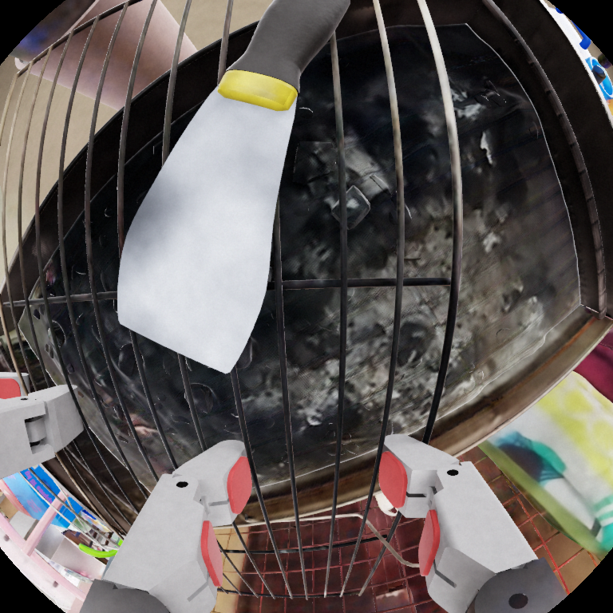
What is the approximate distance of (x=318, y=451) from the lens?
24.3 centimetres

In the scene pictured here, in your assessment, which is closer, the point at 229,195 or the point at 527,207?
the point at 229,195

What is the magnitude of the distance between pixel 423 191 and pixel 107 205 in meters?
0.253

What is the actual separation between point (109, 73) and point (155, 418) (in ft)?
1.134

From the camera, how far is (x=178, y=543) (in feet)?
0.192

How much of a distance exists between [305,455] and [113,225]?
280 millimetres

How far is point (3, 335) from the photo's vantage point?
20.2 centimetres

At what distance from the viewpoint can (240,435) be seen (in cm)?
23.8

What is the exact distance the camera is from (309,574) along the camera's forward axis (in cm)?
59.4

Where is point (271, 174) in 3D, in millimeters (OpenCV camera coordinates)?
(-13, -51, 94)

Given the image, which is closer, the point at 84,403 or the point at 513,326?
the point at 513,326

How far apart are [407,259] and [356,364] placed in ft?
0.308

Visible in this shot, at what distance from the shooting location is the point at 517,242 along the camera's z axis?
19.1cm

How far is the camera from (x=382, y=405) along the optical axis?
0.229m

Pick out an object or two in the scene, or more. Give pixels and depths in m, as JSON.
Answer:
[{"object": "wire grill grate", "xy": [452, 306], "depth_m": 0.113}, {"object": "metal scraper", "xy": [230, 144], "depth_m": 0.090}]

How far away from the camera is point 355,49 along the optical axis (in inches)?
5.39

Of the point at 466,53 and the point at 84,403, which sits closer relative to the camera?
the point at 466,53

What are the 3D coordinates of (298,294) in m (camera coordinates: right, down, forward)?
(-0.006, -0.009, 0.193)
